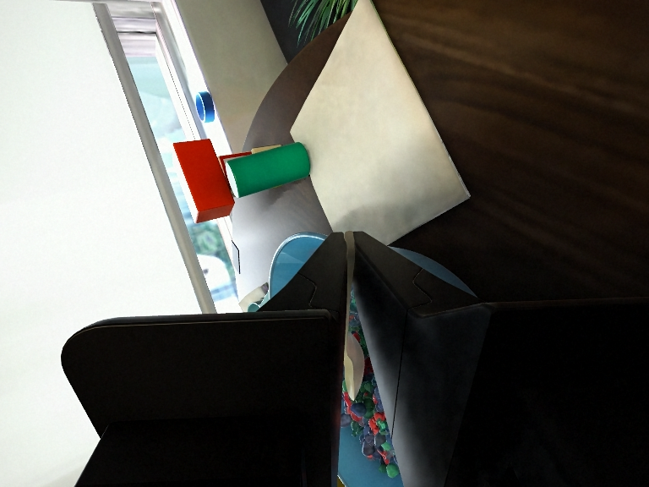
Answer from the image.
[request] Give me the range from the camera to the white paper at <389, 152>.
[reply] The distance from the camera to the white paper at <389, 152> is 19.4 centimeters.
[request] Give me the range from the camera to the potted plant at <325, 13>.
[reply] The distance from the camera to the potted plant at <325, 13> is 83.1 centimeters.
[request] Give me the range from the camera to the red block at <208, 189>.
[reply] The distance from the camera to the red block at <208, 189> is 26.5 centimeters.
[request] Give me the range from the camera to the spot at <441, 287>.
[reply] The distance from the camera to the spot at <441, 287> is 6.7 centimeters.
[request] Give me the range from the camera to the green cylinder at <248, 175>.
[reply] The distance from the camera to the green cylinder at <248, 175> is 24.8 centimeters.
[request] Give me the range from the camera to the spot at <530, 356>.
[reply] The distance from the camera to the spot at <530, 356> is 3.8 centimeters.
